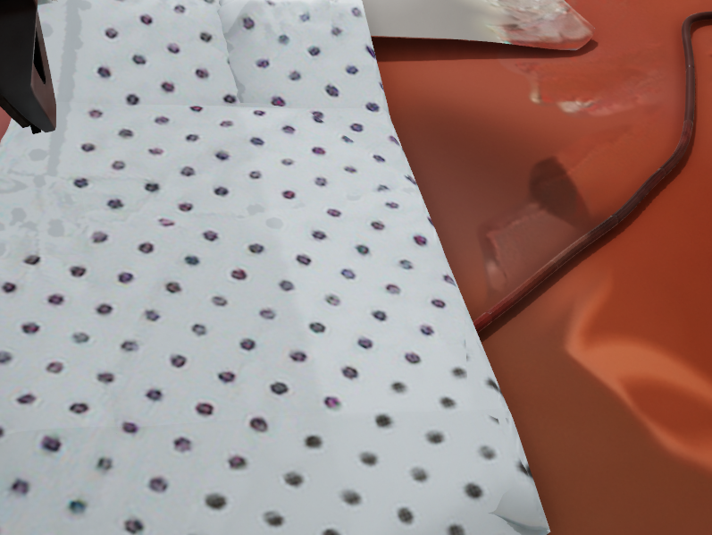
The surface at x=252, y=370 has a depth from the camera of 53 centimeters.
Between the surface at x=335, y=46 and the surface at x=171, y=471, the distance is 30 centimeters.
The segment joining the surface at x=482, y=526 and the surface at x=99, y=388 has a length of 16 centimeters.
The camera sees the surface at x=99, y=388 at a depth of 52 centimeters.
